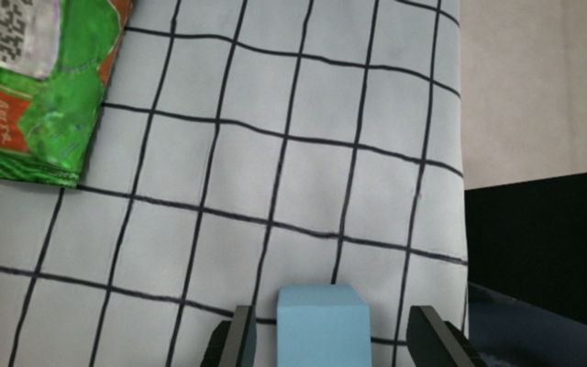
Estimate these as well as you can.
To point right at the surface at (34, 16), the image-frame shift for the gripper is up.
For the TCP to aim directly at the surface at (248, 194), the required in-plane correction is 4 cm to the left and 4 cm up.
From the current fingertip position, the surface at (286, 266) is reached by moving 2 cm to the left, 1 cm up and 3 cm forward.
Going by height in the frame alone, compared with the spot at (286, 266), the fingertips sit lower.
